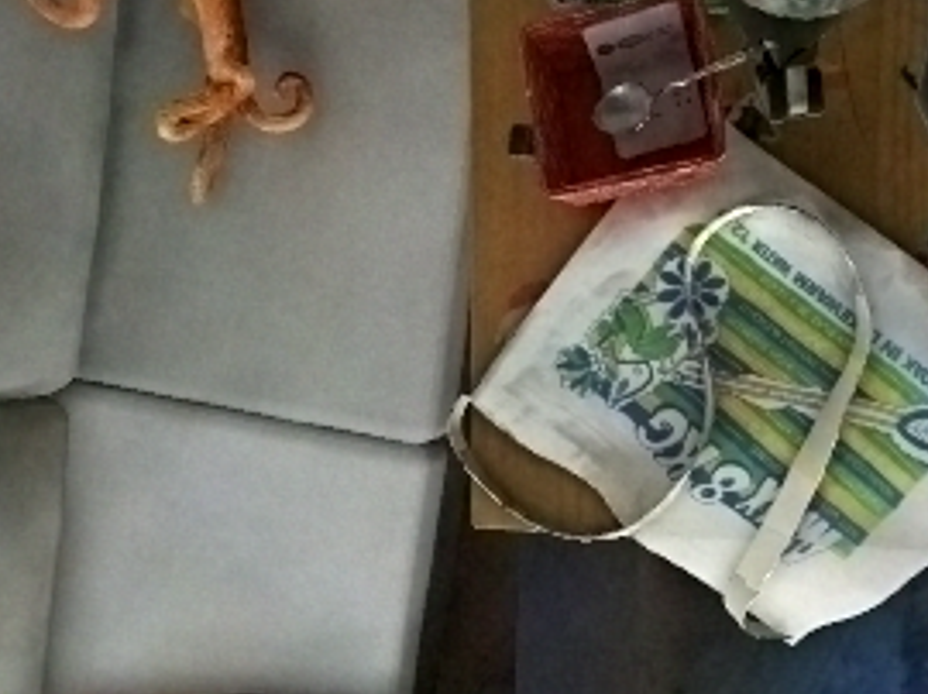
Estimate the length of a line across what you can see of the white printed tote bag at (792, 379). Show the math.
Actual size ≈ 29.3 cm
Opposite edges: (658, 552), (896, 245)
Size in pixels = √((896 − 658)² + (552 − 245)²) = 388 px
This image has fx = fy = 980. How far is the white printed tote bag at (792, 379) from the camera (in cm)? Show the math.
Depth = focal length × actual size ÷ size in pixels = 980 × 29.3 ÷ 388 = 74.0 cm
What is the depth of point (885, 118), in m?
0.723
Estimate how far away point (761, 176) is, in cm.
73.8
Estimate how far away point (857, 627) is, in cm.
122.8
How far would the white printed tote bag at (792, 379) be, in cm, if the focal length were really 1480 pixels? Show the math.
Depth = focal length × actual size ÷ size in pixels = 1480 × 29.3 ÷ 388 = 111.8 cm
